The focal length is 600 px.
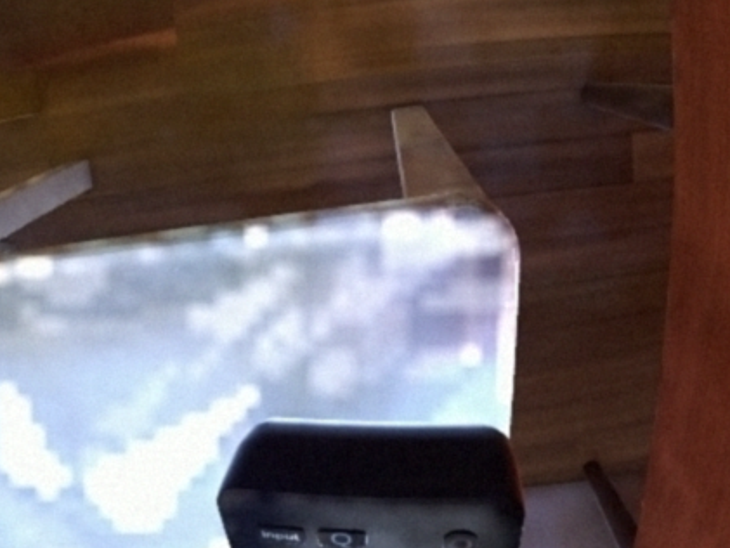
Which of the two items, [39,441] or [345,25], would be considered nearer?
[39,441]

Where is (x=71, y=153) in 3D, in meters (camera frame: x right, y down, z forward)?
(-0.354, -0.137, 0.650)

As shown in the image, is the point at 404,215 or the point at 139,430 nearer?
the point at 404,215

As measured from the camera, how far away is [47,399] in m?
0.23

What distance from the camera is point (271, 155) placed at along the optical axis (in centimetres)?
64.2

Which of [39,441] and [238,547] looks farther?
[39,441]

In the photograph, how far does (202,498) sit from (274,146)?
45.8 cm

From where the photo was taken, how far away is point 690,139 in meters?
0.33

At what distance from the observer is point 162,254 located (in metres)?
0.20

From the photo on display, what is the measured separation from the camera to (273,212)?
2.177 feet

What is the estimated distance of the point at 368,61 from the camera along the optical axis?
0.60m

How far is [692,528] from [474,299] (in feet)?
0.99

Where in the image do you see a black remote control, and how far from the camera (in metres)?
[441, 512], 0.095 metres

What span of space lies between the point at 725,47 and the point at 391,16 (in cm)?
39.3

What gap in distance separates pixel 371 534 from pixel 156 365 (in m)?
0.15

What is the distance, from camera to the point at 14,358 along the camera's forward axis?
8.85 inches

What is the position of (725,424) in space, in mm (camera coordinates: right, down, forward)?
(217, 97, 311)

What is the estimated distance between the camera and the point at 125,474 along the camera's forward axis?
24.6 centimetres
